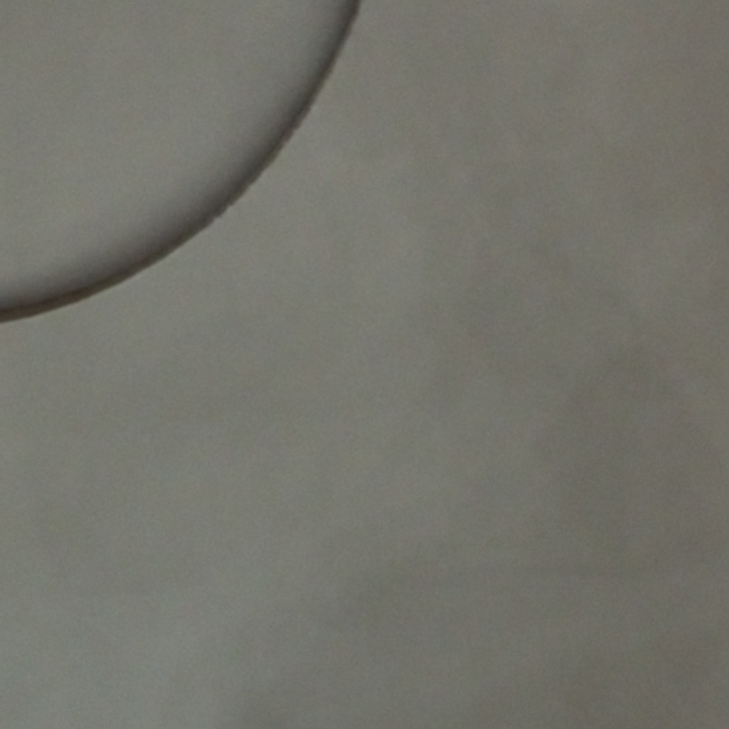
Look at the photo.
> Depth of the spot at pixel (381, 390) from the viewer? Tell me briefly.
Estimated at 11.2 cm.
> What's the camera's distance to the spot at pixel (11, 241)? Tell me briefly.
Approximately 11.5 cm.
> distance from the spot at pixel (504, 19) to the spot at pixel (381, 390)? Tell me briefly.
They're about 2.9 cm apart.
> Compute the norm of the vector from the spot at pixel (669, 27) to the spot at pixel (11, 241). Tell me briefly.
Close to 5.3 cm.
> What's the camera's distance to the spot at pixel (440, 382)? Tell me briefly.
It's about 11.1 cm away.
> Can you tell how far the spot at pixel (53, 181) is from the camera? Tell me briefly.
The depth is 11.4 cm.
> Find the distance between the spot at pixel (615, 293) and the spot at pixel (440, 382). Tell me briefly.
1.5 cm
